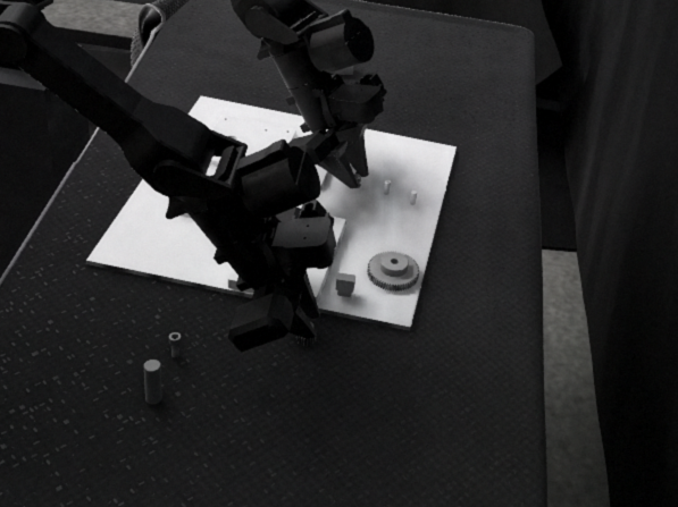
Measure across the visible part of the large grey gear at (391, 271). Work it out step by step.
True size: about 6.3 cm
Endpoints: (366, 271), (418, 271)
Size in the image = 418 - 366 = 52 px
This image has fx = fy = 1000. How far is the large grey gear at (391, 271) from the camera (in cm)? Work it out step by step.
Distance from the camera = focal length * true size / size in the image = 1000 * 6.3 / 52 = 121.2 cm
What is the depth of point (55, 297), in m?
1.112
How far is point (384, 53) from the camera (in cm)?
165.9
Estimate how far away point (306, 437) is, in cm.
100.6
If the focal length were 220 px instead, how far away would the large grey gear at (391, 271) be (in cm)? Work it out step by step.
Distance from the camera = focal length * true size / size in the image = 220 * 6.3 / 52 = 26.7 cm
